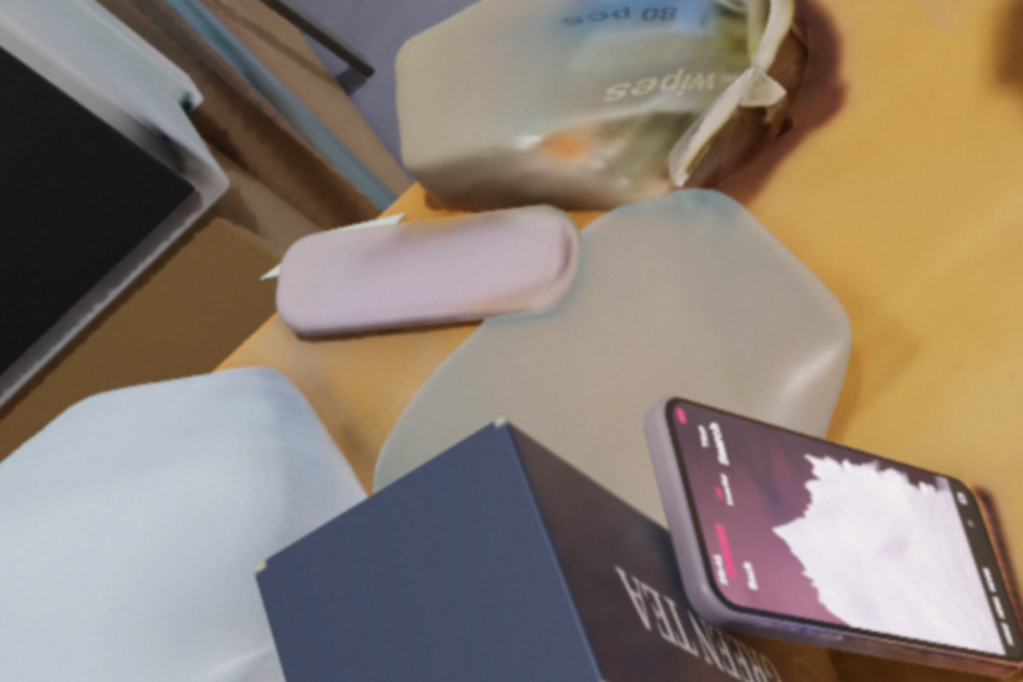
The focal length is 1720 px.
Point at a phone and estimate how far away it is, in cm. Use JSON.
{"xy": [847, 556], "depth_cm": 55.1}
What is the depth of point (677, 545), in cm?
50.6
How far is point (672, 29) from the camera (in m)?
0.69
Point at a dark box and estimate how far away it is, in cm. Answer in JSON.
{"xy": [542, 681], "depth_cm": 40.8}
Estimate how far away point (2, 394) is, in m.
1.18
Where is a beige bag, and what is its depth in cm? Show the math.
Pixel: (511, 96)
Edges: (397, 114), (806, 40)
Apparent span = √((806 - 397)² + (114 - 40)²) = 416 px
Actual span ≈ 18.0 cm
Distance from the camera = focal length × actual span / apparent span = 1720 × 18.0 / 416 = 74.4 cm
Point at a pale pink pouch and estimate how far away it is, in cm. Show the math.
Pixel: (368, 291)
Edges: (422, 220), (435, 322)
Apparent span = √((435 - 422)² + (322 - 220)²) = 103 px
Actual span ≈ 4.7 cm
Distance from the camera = focal length × actual span / apparent span = 1720 × 4.7 / 103 = 78.5 cm
